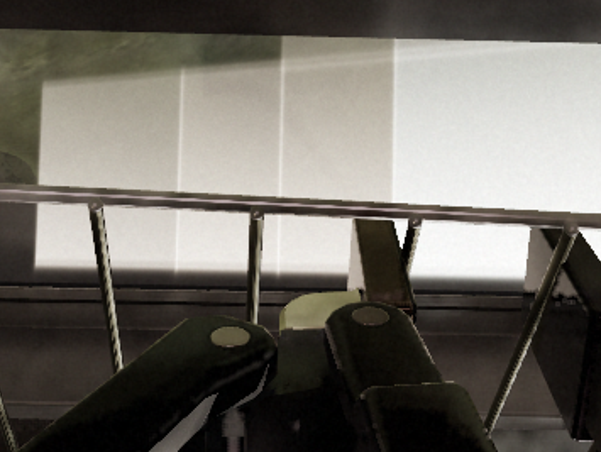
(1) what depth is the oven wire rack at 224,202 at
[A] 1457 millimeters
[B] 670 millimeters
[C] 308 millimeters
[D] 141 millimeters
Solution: [D]
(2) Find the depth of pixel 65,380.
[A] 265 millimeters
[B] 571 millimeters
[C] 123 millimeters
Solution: [A]
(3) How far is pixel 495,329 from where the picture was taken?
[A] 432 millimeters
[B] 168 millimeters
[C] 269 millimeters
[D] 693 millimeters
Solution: [C]
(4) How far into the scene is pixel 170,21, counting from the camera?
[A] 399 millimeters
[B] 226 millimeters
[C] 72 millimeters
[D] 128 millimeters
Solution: [D]
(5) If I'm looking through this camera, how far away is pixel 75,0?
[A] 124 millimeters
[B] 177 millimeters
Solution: [A]
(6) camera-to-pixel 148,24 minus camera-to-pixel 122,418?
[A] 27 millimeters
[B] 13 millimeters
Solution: [A]
